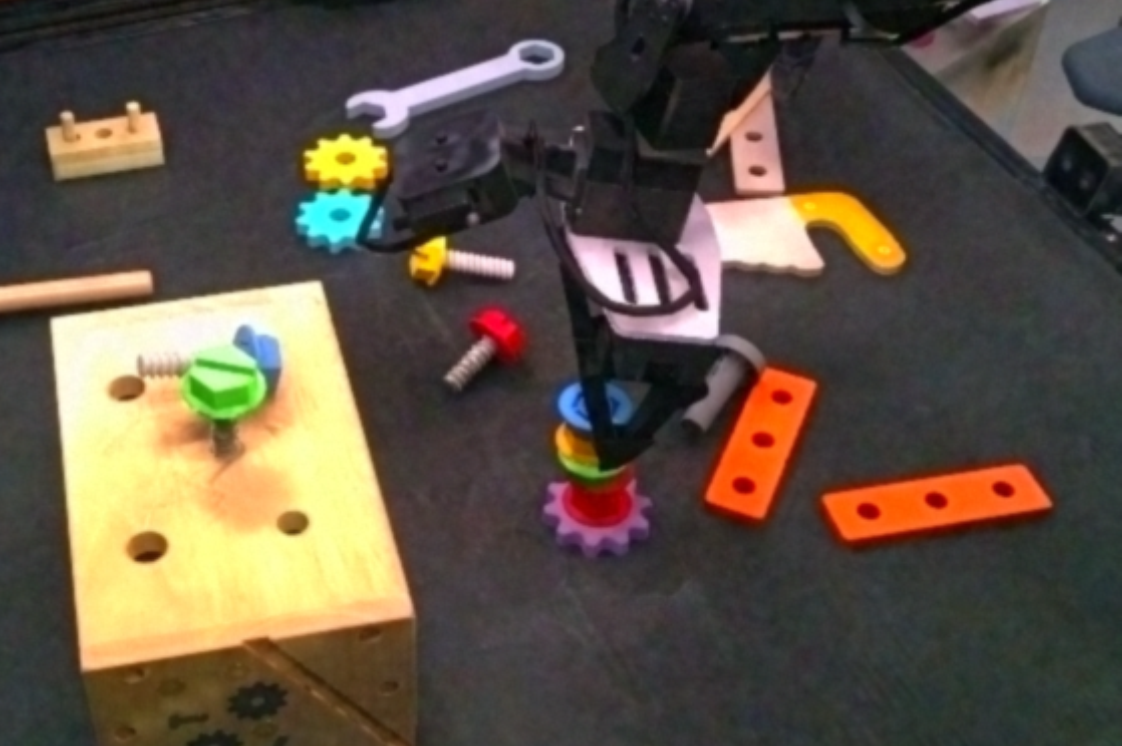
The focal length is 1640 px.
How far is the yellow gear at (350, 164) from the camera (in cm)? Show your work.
Physical span ≈ 5.2 cm
Opposite edges: (305, 164), (386, 164)
Apparent span = 386 - 305 = 81 px
Distance = focal length × physical span / apparent span = 1640 × 5.2 / 81 = 105.3 cm
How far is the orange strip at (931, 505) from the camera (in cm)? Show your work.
Physical span ≈ 11.2 cm
Opposite edges: (829, 522), (1041, 488)
Apparent span = √((1041 - 829)² + (522 - 488)²) = 215 px
Distance = focal length × physical span / apparent span = 1640 × 11.2 / 215 = 85.4 cm
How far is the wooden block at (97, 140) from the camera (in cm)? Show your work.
Physical span ≈ 7.1 cm
Opposite edges: (48, 148), (158, 131)
Apparent span = √((158 - 48)² + (148 - 131)²) = 111 px
Distance = focal length × physical span / apparent span = 1640 × 7.1 / 111 = 104.9 cm
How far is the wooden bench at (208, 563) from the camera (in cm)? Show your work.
Physical span ≈ 12.6 cm
Opposite edges: (74, 588), (391, 530)
Apparent span = √((391 - 74)² + (588 - 530)²) = 322 px
Distance = focal length × physical span / apparent span = 1640 × 12.6 / 322 = 64.2 cm
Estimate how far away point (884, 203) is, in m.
1.016
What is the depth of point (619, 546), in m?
0.803
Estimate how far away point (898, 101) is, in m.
1.100
